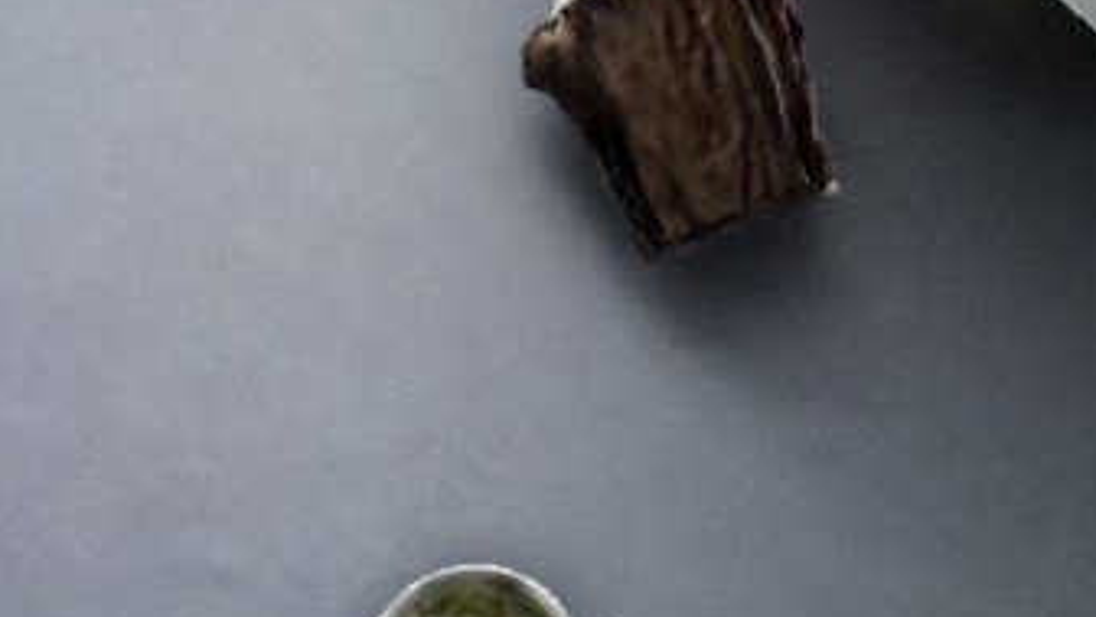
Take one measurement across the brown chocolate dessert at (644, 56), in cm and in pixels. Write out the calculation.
True span: about 5.9 cm
Endpoints: (522, 81), (801, 25)
Span in the image = sqrt((801 - 522)^2 + (81 - 25)^2) = 285 px
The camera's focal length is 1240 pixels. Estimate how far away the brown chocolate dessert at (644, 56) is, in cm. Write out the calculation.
Depth = focal length * true span / span in the image = 1240 * 5.9 / 285 = 25.7 cm
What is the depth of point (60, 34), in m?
0.28
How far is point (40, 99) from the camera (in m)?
0.28
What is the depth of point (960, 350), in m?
0.28
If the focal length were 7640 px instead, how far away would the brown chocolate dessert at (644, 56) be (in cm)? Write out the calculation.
Depth = focal length * true span / span in the image = 7640 * 5.9 / 285 = 158.2 cm
